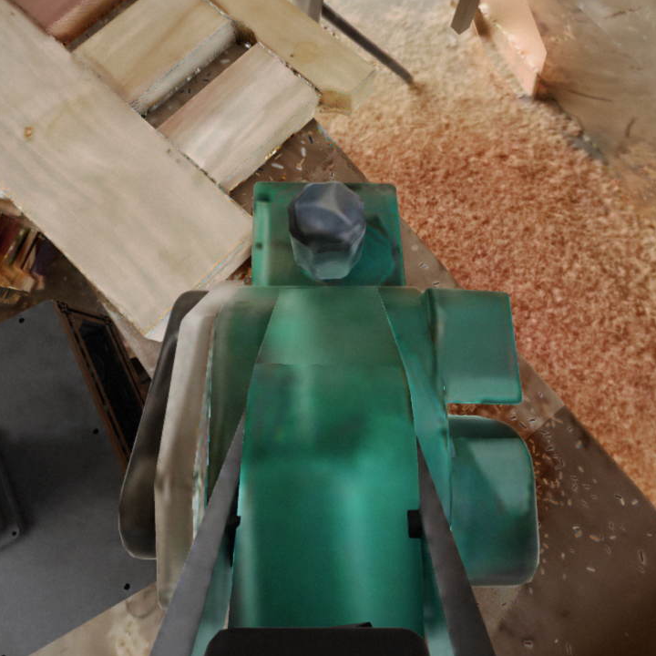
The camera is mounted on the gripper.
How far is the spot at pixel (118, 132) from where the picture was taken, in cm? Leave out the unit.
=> 33.5
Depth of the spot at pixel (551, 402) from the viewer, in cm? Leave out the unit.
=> 31.6
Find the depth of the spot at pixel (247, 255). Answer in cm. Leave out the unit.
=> 33.6
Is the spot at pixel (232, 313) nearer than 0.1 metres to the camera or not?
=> No.
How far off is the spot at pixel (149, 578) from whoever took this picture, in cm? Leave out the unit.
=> 53.6
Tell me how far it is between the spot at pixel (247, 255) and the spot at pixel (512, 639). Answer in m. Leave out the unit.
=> 0.408
